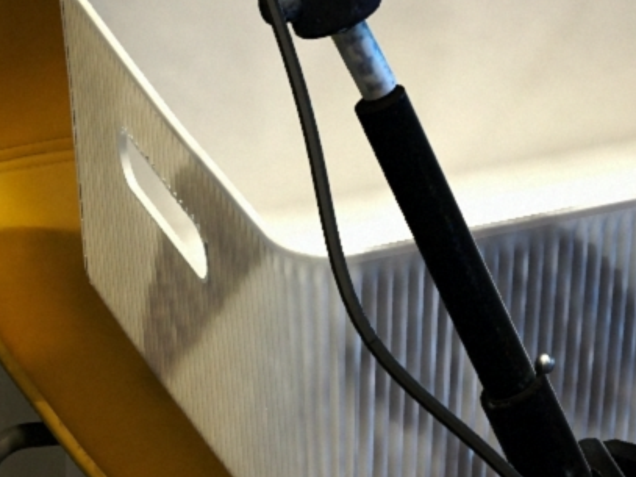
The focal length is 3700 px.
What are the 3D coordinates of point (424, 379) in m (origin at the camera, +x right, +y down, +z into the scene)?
(0.042, 0.055, 1.447)

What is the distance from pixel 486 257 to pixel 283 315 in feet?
0.267

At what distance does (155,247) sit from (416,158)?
1.312 ft

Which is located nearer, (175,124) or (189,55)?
(175,124)

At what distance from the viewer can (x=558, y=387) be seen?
1.475m

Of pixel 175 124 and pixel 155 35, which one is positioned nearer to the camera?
pixel 175 124

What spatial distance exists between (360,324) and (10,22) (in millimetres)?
650

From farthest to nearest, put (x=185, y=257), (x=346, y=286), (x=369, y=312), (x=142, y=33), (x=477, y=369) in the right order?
(x=142, y=33) → (x=185, y=257) → (x=369, y=312) → (x=477, y=369) → (x=346, y=286)

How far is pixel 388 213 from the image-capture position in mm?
1739

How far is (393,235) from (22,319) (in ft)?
0.604

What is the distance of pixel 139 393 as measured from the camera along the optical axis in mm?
1614

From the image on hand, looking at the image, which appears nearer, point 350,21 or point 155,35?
point 350,21

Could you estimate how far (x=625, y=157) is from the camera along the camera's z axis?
70.32 inches

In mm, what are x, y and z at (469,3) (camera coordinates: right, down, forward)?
(70, -109, 1717)

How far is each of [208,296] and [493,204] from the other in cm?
28.2

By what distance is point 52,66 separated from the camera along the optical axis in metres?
1.726

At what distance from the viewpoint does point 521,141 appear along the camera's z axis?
1761 millimetres

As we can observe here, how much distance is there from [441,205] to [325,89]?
0.529 metres

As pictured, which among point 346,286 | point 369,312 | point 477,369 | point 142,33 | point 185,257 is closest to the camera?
point 346,286

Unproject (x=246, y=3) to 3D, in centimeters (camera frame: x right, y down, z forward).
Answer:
(-3.2, -10.6, 166.9)

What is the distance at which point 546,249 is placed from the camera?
4.710 ft

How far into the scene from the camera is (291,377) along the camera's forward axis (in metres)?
1.437

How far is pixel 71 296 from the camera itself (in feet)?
5.511
